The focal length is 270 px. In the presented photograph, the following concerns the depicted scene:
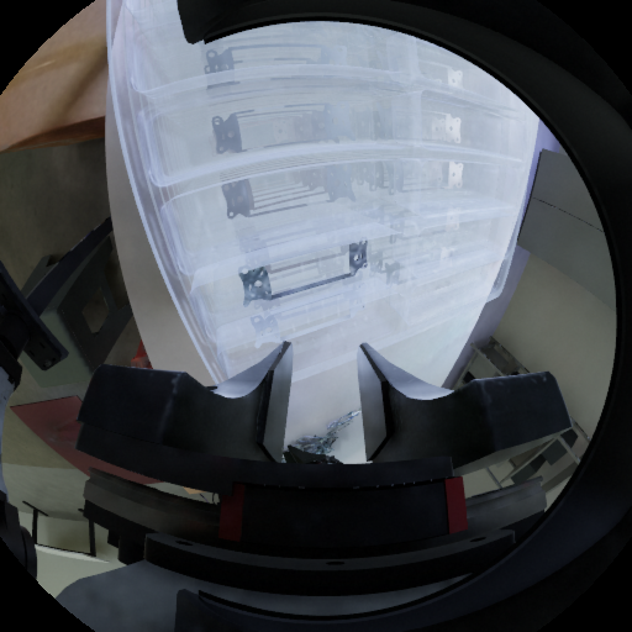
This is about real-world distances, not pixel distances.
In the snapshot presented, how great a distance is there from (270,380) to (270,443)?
2.4 centimetres

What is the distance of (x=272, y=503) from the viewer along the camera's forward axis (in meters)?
0.026

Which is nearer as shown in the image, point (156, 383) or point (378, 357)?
point (156, 383)

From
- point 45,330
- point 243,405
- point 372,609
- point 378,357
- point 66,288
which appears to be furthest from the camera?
point 66,288

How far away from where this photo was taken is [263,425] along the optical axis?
83 millimetres

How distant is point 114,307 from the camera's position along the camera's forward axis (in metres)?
0.858

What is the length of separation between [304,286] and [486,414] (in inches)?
7.09

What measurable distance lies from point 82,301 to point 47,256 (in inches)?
18.04

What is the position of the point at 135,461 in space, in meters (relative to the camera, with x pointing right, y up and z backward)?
(-0.025, -0.020, -0.027)

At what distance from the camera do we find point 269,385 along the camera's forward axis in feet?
0.302

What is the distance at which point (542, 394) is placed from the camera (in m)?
0.032

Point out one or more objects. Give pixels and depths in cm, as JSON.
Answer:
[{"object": "metal bracket", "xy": [249, 296], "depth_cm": 19.1}]

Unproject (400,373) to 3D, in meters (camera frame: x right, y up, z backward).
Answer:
(0.032, -0.021, -0.094)

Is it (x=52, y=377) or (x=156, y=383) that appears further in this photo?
(x=52, y=377)

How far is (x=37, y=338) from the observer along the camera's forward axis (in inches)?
10.51

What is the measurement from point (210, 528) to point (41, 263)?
1322 millimetres

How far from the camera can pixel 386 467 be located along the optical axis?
0.028 metres

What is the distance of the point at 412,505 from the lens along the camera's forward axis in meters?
0.026
